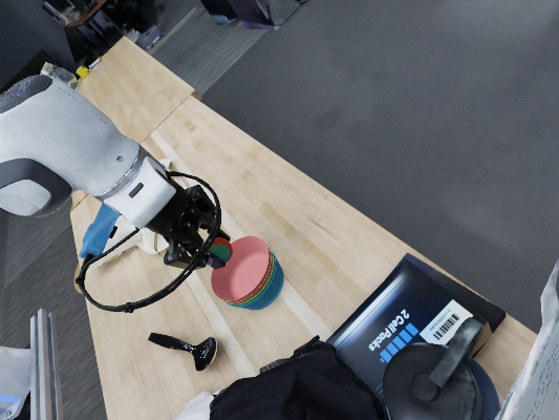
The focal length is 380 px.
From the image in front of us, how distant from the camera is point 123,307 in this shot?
0.442 meters

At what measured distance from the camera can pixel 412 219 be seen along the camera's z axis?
1747 millimetres

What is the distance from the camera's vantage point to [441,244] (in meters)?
1.612

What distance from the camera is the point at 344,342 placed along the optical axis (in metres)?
0.488

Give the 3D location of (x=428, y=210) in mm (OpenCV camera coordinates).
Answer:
(680, 2, 1731)

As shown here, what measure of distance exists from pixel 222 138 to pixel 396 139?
51.16 inches

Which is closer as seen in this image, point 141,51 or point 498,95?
point 498,95

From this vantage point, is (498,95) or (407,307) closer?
(407,307)

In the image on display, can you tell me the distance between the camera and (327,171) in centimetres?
221.5

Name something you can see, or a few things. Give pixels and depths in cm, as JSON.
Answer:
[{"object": "black spoon", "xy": [206, 350], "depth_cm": 67.1}, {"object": "blue bowl", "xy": [257, 305], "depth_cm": 63.2}, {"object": "red bowl", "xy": [249, 266], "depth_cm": 69.0}]

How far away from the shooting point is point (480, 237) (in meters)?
1.537

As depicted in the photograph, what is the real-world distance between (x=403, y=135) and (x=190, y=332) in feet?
5.587

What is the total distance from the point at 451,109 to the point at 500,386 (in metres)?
1.840

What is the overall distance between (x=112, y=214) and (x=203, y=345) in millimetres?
294

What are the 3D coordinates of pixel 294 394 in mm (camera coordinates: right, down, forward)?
(17, 213, 441)

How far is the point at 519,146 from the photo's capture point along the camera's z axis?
1.666 m

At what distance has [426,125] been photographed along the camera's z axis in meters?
2.014

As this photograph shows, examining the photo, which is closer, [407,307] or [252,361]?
[407,307]
